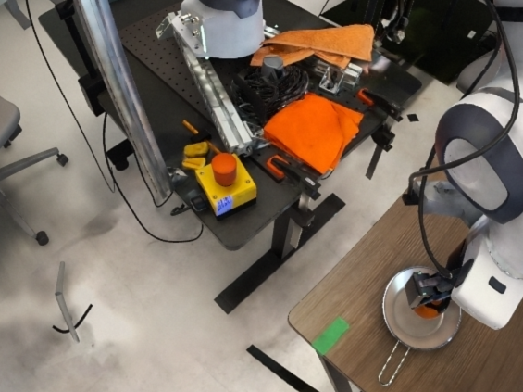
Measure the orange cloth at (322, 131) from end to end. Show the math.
Real size ≈ 13.6 cm
Edges: (283, 108), (345, 145)
Size in pixels = √((345 − 283)² + (145 − 108)²) = 72 px
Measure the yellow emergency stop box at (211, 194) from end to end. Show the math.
Real size ≈ 10.1 cm
Edges: (193, 206), (247, 172)
Size in pixels = √((247 − 193)² + (206 − 172)²) = 64 px
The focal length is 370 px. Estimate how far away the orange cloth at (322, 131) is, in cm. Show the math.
Distance = focal length × real size ÷ size in pixels = 370 × 13.6 ÷ 72 = 69.9 cm
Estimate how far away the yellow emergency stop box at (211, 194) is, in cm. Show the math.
Distance = focal length × real size ÷ size in pixels = 370 × 10.1 ÷ 64 = 58.4 cm
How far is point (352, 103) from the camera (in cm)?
74.3
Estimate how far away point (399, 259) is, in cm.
58.0
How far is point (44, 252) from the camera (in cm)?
120.5
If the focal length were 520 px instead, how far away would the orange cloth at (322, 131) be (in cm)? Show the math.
Distance = focal length × real size ÷ size in pixels = 520 × 13.6 ÷ 72 = 98.2 cm
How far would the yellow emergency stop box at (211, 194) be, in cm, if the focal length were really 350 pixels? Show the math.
Distance = focal length × real size ÷ size in pixels = 350 × 10.1 ÷ 64 = 55.2 cm
